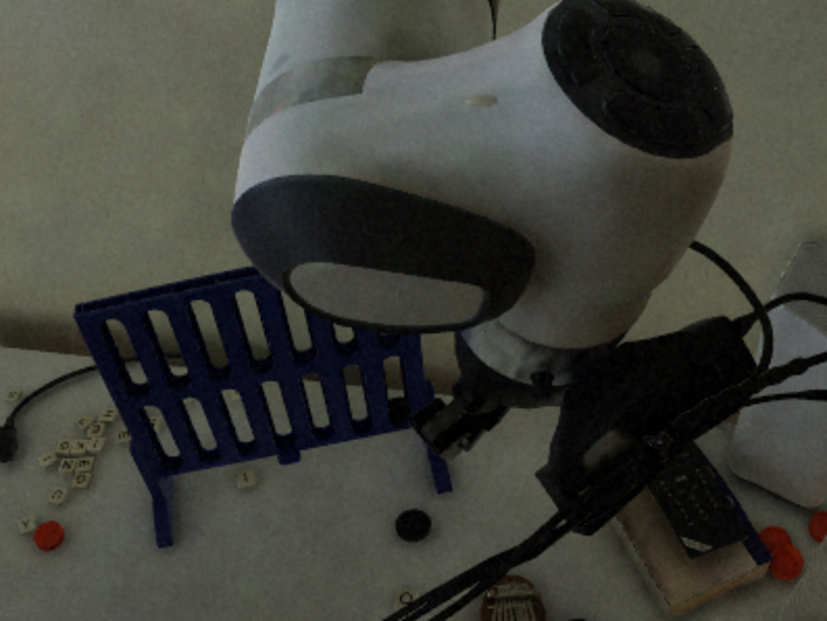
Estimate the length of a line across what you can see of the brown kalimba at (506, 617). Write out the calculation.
True span ≈ 5.3 cm
Endpoints: (479, 617), (545, 617)
Apparent span = 545 − 479 = 66 px
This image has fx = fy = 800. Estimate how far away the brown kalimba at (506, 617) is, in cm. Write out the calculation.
Depth = focal length × true span ÷ apparent span = 800 × 5.3 ÷ 66 = 64.2 cm
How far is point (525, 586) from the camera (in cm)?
62.7
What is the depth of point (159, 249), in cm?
85.1
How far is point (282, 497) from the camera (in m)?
0.740
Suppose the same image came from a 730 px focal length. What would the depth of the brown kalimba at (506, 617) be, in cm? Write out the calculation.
Depth = focal length × true span ÷ apparent span = 730 × 5.3 ÷ 66 = 58.6 cm
